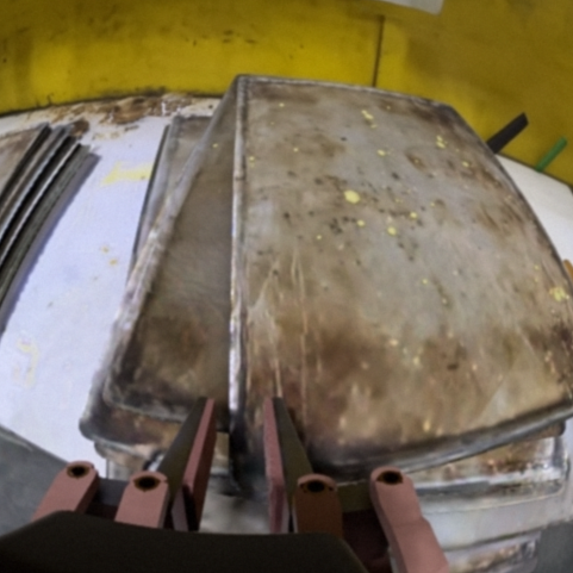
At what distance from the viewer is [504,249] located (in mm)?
237

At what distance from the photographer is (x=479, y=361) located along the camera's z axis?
0.583 feet

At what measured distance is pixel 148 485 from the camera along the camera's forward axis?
6.0 centimetres

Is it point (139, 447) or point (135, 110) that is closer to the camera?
point (139, 447)

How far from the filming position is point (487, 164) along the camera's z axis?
1.030 ft

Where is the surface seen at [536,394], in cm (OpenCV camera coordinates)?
(17.5, 7.3, 16.8)

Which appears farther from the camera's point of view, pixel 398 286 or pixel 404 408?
pixel 398 286

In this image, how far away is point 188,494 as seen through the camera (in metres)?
0.068

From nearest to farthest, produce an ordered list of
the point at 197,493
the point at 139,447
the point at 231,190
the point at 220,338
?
the point at 197,493 < the point at 139,447 < the point at 220,338 < the point at 231,190

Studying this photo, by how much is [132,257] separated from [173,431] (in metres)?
0.147

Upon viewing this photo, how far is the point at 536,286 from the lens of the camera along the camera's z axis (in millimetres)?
220

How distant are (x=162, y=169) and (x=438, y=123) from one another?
34.5cm

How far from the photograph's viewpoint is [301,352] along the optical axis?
0.559 feet

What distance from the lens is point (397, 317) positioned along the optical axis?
0.619 ft

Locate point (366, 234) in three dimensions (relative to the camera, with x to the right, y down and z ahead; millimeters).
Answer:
(57, -37, 223)

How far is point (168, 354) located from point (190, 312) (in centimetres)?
2.8

